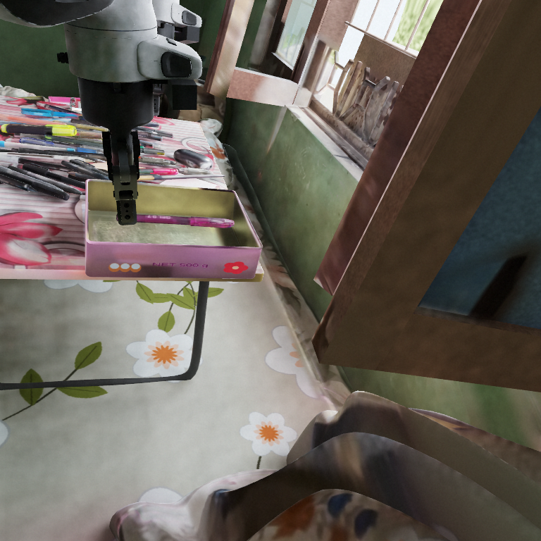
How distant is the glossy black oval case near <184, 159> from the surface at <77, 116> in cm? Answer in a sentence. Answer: Measured in 3D, the distance from the surface at <77, 116> to the glossy black oval case near <184, 159> is 26.3 cm.
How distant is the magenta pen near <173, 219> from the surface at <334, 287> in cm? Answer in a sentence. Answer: Measured in 3D, the distance from the surface at <334, 287> to the magenta pen near <173, 219> is 22.0 cm.
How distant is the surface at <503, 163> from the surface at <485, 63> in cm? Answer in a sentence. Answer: Measured in 3D, the distance from the surface at <485, 63> to the surface at <503, 163> is 7.9 cm.
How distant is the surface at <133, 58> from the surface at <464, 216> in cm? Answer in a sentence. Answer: Measured in 3D, the distance from the surface at <464, 216> to the surface at <133, 58> is 33.7 cm.
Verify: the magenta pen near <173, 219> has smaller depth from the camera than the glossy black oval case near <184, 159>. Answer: Yes
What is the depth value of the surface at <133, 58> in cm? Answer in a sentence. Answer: The estimated depth of the surface at <133, 58> from the camera is 47.0 cm.
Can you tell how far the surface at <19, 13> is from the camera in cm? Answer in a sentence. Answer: The range from the camera to the surface at <19, 13> is 37.7 cm.
